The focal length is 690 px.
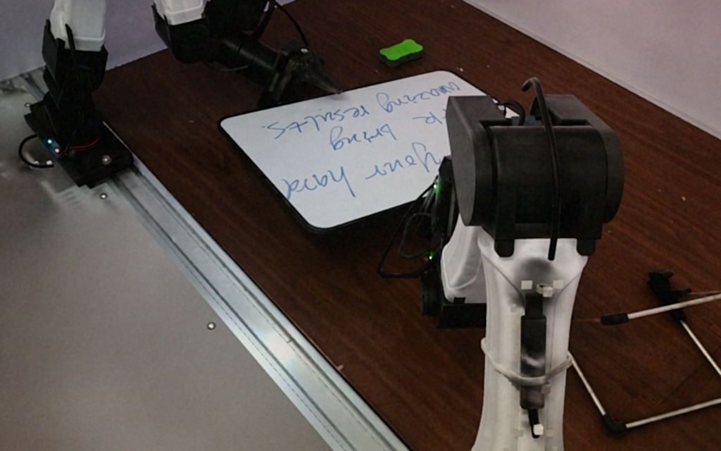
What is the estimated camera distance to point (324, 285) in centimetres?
82.5

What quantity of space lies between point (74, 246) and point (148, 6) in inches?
20.97

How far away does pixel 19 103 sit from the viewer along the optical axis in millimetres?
1057

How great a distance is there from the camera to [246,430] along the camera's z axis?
69.0 centimetres

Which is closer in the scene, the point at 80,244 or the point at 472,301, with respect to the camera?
the point at 472,301

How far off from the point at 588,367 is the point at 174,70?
2.600 ft

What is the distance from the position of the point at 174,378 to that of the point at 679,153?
773 mm

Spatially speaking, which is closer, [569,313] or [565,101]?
[569,313]

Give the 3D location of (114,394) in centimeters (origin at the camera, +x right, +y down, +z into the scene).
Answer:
(-25.5, 17.5, 71.5)

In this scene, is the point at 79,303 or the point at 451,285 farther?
the point at 79,303

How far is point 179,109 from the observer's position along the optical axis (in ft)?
3.488

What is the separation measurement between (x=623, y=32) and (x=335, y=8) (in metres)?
0.512

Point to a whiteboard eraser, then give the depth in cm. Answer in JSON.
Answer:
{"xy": [398, 57], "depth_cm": 114.5}

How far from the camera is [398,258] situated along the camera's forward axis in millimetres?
857

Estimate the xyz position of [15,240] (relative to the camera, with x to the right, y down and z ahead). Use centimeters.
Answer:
(-43.2, 1.9, 86.1)

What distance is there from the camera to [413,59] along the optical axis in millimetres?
1169

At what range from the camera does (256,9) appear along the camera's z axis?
3.224 feet

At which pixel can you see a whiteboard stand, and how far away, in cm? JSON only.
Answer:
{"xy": [661, 280], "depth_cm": 81.0}

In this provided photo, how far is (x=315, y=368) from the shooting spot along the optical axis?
2.477 feet
